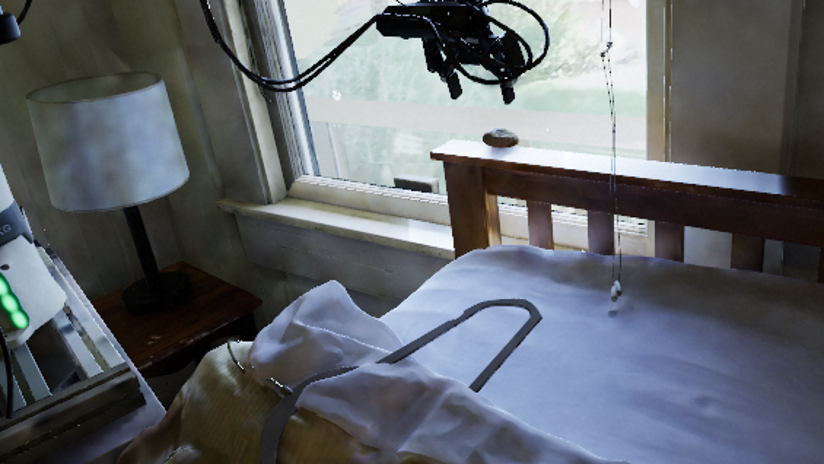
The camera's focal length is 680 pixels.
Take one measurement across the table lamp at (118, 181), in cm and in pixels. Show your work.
Actual span ≈ 53.8 cm
Edge pixels: (92, 76), (151, 313)
Apparent span = √((151 − 92)² + (313 − 76)²) = 244 px
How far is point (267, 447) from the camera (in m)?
0.575
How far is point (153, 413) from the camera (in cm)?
70.3
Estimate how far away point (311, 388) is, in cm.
61.7
